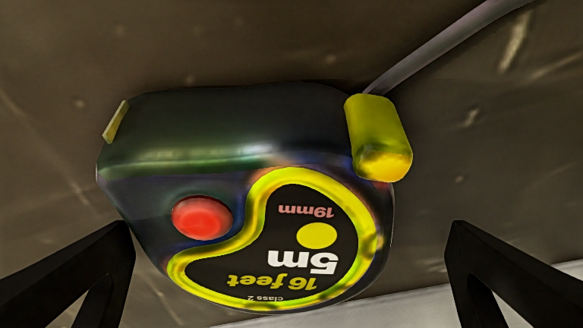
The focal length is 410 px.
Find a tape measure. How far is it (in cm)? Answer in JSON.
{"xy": [257, 232], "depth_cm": 10.3}
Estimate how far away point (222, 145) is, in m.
0.093
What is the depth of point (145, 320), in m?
0.199
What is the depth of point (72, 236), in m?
0.158
